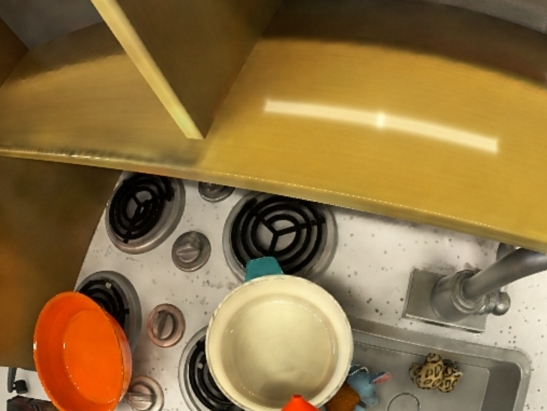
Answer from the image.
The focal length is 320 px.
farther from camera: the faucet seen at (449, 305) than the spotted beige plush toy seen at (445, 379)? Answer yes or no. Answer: no
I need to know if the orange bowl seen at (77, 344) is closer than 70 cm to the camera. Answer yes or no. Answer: yes
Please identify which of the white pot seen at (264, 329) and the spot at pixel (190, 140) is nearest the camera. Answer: the spot at pixel (190, 140)
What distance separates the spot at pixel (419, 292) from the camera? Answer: ~28.3 cm
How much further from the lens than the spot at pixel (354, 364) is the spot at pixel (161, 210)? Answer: ~6.2 cm
